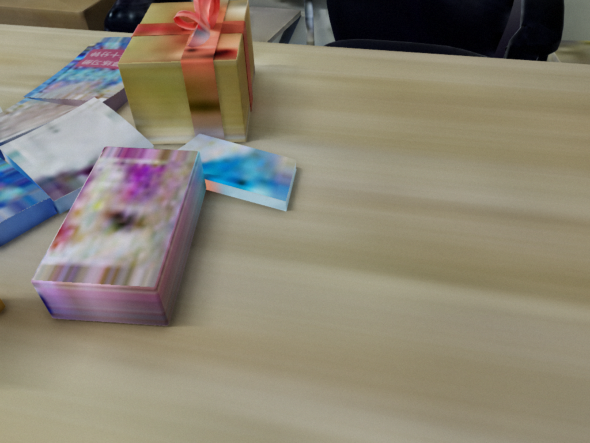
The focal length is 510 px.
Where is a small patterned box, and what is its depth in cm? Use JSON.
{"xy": [127, 194], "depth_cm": 52.5}
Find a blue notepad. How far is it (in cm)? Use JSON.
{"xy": [266, 175], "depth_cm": 60.7}
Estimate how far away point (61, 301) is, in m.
0.458
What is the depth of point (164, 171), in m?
0.552
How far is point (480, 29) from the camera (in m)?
1.460
